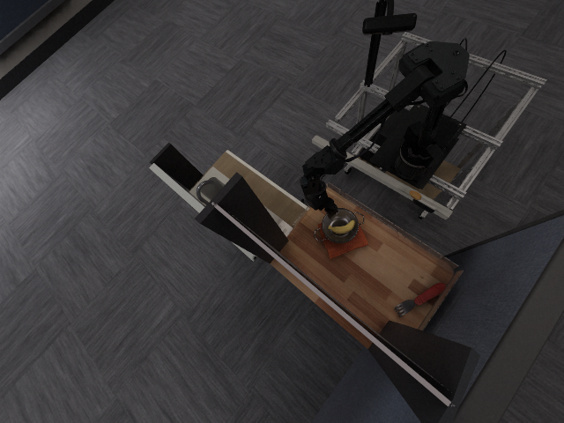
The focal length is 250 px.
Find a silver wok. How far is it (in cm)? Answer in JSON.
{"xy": [345, 214], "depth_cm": 70.5}
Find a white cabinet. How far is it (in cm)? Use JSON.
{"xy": [247, 165], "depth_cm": 98.4}
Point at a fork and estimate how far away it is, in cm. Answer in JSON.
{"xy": [431, 294], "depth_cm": 60.4}
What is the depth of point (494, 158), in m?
1.288
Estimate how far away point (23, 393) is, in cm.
134.5
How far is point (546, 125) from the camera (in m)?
1.293
